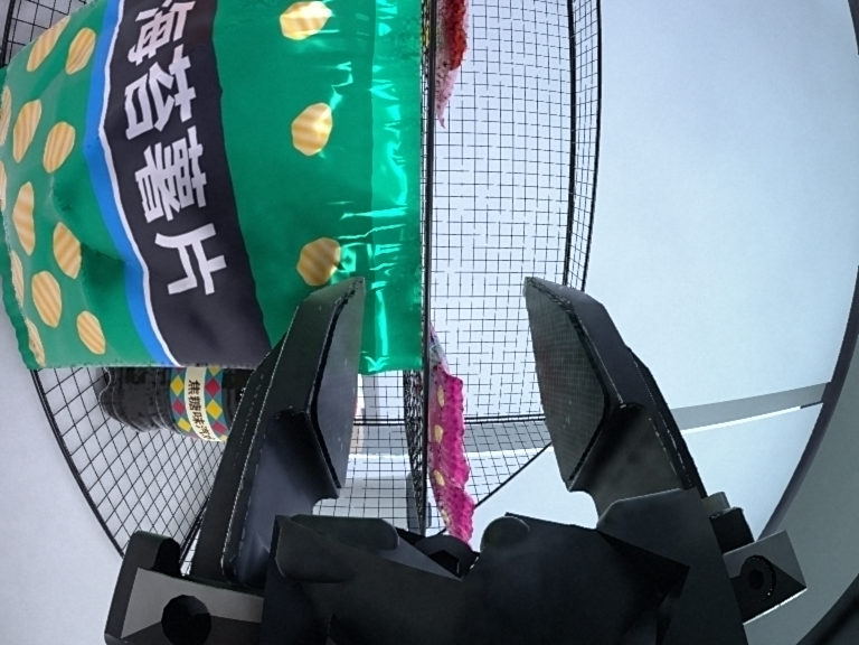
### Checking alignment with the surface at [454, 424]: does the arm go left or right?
Right

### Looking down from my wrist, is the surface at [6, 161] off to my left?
Yes

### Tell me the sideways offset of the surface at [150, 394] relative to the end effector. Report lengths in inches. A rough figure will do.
Left by 6 inches

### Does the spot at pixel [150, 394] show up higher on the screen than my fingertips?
No

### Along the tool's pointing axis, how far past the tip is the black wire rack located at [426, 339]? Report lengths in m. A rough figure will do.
0.08 meters

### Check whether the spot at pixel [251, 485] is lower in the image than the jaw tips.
Yes

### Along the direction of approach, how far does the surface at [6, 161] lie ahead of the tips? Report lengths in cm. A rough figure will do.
2 centimeters

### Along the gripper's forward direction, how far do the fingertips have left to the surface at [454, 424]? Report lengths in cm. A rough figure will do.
5 centimeters

